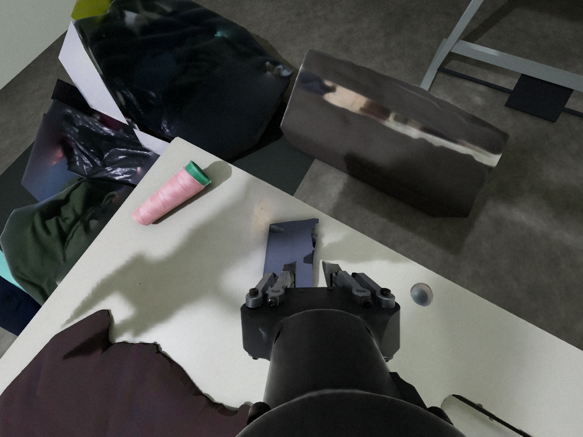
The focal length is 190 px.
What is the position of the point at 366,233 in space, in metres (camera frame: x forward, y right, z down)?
(1.018, 0.393, 0.076)

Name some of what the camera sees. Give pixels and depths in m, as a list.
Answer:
- pink thread cone (153, 207): 0.255 m

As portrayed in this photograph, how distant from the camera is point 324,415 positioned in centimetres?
3.6

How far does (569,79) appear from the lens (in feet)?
3.296

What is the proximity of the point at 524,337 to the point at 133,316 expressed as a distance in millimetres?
465

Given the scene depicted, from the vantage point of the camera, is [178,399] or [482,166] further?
[482,166]

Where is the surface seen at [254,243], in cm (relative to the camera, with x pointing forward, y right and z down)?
(26.3, -5.0, 3.4)

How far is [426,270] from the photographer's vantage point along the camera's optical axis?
0.244 metres

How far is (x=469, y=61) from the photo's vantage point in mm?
1284

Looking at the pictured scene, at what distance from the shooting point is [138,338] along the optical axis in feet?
0.784

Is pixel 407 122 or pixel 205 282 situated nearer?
pixel 205 282

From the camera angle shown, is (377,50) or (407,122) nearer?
(407,122)

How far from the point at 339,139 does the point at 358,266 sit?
823 mm

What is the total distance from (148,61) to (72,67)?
34.8cm

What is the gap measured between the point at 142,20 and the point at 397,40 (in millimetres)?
1603

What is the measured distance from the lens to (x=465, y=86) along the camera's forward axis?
123.2cm

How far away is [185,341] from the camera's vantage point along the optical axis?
0.236 meters

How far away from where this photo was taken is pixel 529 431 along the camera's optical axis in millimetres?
199
